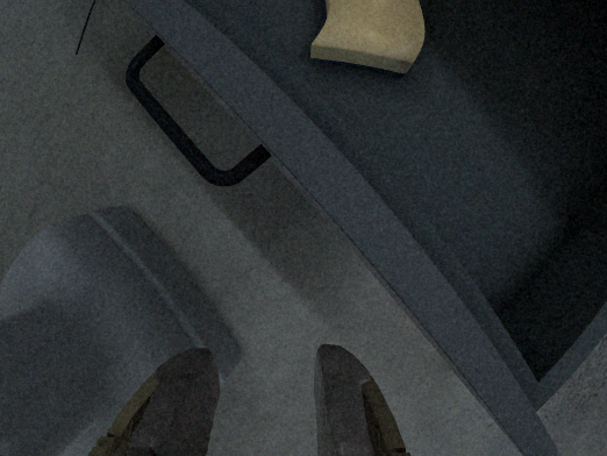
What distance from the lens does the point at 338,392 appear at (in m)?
0.077

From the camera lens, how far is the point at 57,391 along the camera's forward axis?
0.763 ft

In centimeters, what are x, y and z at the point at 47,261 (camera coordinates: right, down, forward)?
(-35.7, 4.2, 35.7)

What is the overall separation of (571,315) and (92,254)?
0.535 metres

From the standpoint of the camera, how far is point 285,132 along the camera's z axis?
0.114m

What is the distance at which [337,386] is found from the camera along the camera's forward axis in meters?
0.080

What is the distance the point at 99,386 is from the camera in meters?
0.300

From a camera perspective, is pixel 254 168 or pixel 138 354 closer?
pixel 254 168

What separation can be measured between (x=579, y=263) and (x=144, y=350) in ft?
1.580

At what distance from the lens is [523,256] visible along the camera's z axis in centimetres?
22.8

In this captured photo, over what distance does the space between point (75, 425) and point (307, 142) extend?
370 mm

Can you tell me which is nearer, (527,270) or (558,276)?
(558,276)

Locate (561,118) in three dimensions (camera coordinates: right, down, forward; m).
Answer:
(0.231, -0.102, 0.220)

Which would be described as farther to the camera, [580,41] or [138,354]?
[138,354]

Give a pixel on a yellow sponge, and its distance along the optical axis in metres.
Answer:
(390,38), 0.192 metres

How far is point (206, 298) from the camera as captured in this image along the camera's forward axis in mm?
587

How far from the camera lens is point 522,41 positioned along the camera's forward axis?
0.217 metres

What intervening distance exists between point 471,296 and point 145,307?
1.376 feet
